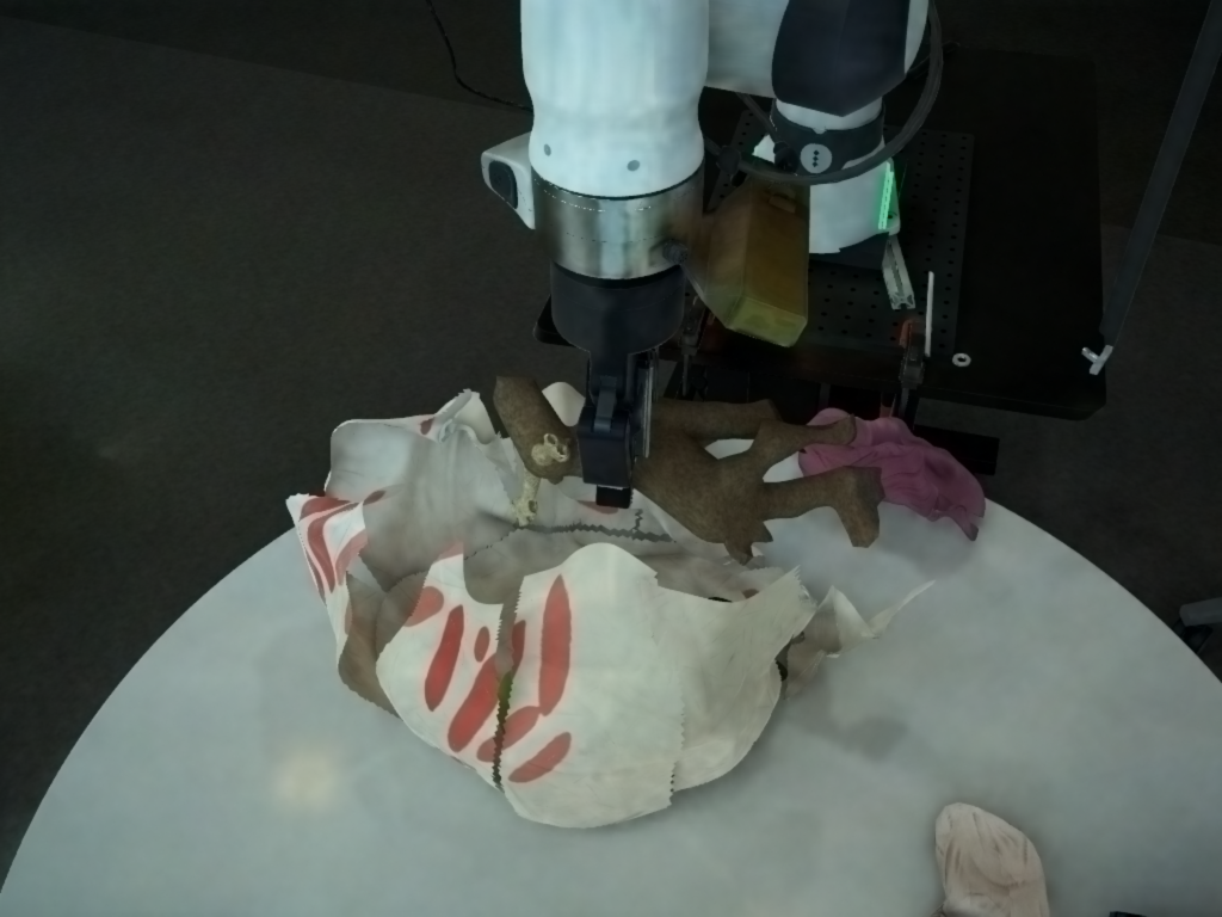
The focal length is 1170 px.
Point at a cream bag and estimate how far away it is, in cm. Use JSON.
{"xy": [664, 660], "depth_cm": 78.4}
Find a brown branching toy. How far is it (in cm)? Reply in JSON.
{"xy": [693, 481], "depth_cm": 69.0}
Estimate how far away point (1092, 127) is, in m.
1.538
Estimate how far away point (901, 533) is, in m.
1.112
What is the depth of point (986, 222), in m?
1.396
